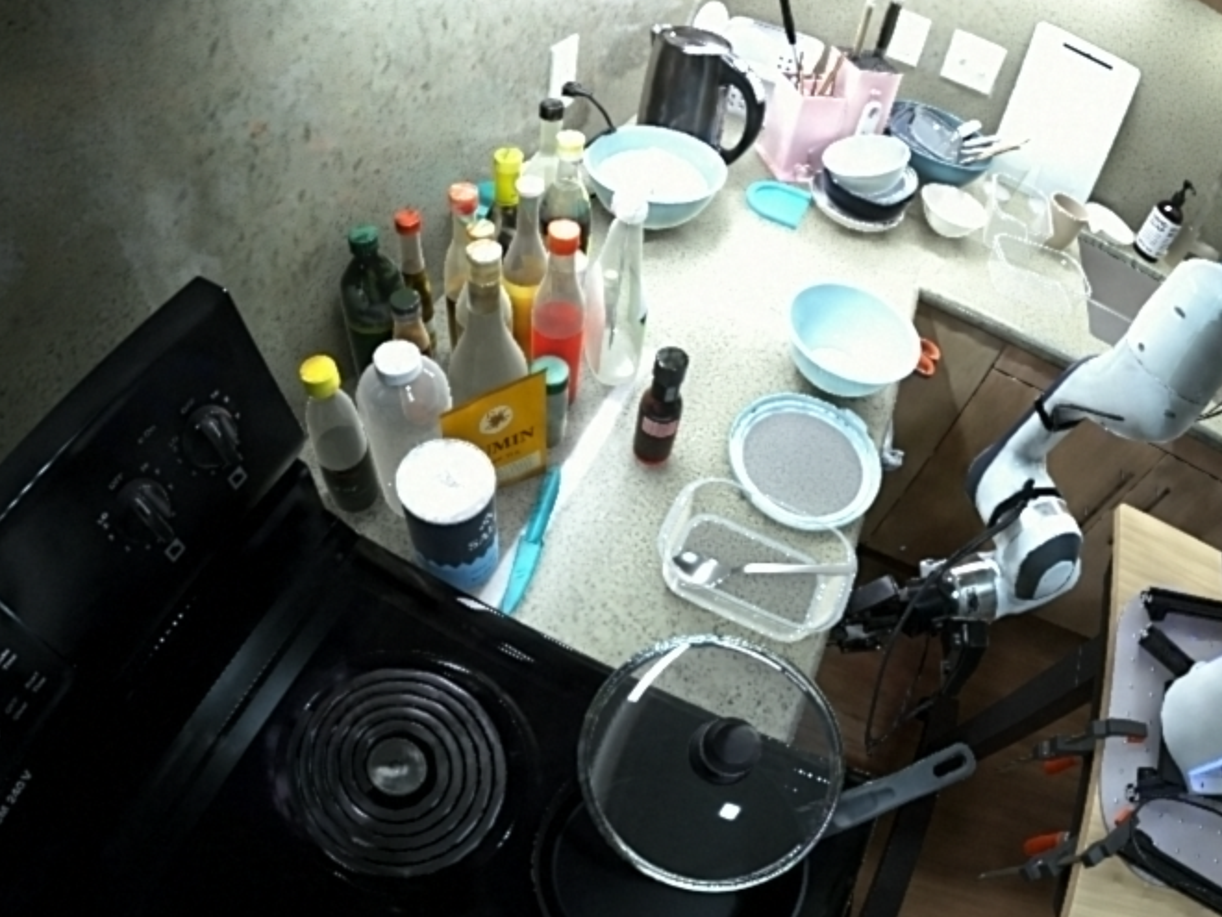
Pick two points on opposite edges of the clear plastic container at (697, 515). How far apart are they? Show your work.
Physical size: about 19.7 cm
Edge pixels: (664, 519), (846, 601)
Apparent size = sqrt((846 - 664)^2 + (601 - 519)^2) = 200 px
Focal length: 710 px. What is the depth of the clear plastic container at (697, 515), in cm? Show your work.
Distance from the camera = focal length * physical size / apparent size = 710 * 19.7 / 200 = 69.9 cm
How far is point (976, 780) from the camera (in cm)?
135.4
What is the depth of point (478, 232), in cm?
64.3
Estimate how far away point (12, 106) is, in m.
0.292
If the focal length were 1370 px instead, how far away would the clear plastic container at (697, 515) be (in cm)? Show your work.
Distance from the camera = focal length * physical size / apparent size = 1370 * 19.7 / 200 = 134.9 cm
